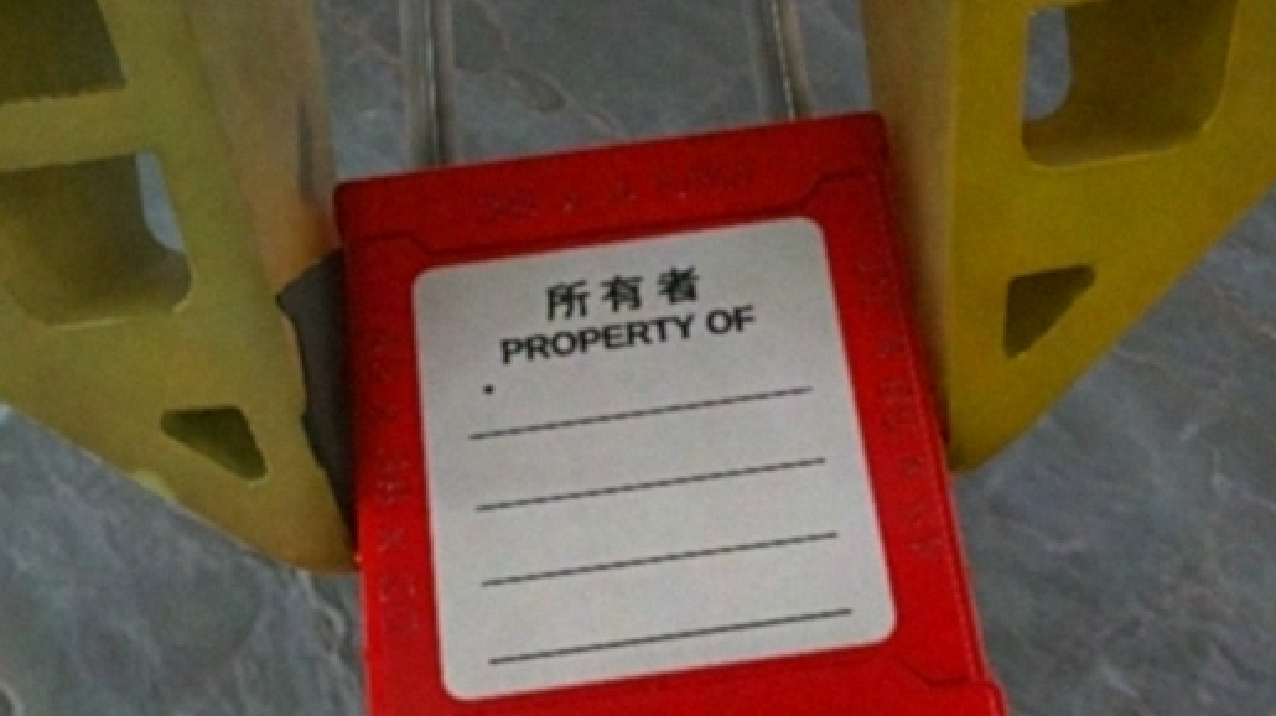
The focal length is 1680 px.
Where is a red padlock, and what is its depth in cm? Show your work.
Pixel: (660, 491)
Endpoints: (352, 354), (906, 280)
Apparent size = √((906 - 352)² + (354 - 280)²) = 559 px
Physical size ≈ 3.6 cm
Distance from the camera = focal length × physical size / apparent size = 1680 × 3.6 / 559 = 10.8 cm
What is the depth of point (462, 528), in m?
0.103
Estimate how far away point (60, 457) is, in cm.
22.0
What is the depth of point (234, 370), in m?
0.098
